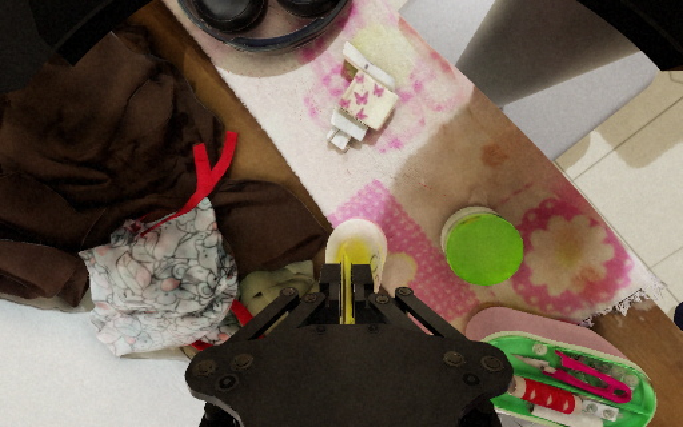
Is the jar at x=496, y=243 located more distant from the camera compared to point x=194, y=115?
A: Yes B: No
B
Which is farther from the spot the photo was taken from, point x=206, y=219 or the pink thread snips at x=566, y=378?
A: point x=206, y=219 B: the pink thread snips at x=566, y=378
A
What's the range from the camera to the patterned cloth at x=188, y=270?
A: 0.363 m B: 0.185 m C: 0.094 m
A
